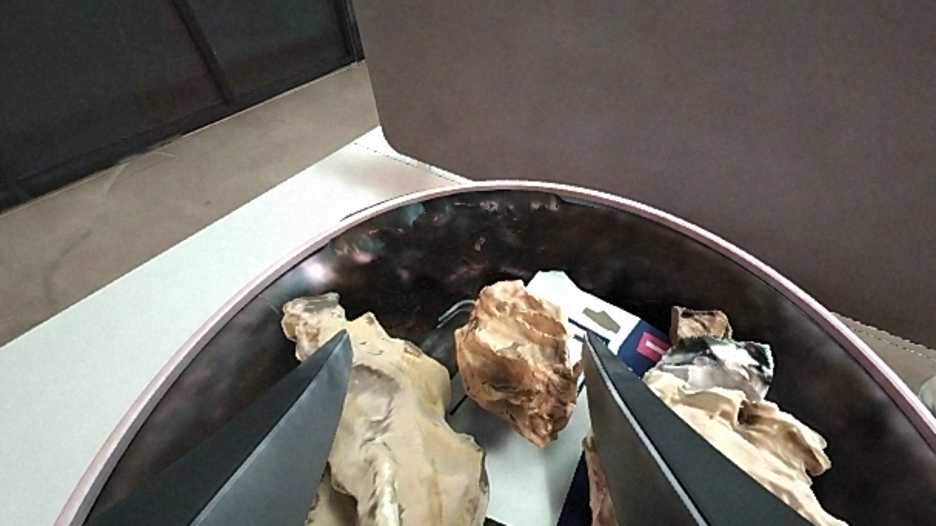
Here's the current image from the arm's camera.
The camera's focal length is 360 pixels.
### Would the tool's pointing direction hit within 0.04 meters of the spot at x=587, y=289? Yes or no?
No.

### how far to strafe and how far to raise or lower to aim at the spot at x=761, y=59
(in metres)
Right by 0.244 meters; up by 0.059 meters.

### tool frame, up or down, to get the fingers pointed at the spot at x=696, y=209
Down.

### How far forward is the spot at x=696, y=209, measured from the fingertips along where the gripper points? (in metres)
0.307 meters.

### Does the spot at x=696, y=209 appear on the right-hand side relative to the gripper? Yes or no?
Yes.

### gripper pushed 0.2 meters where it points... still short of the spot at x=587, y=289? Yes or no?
No.

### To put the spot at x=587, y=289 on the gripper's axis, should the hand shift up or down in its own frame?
Down.

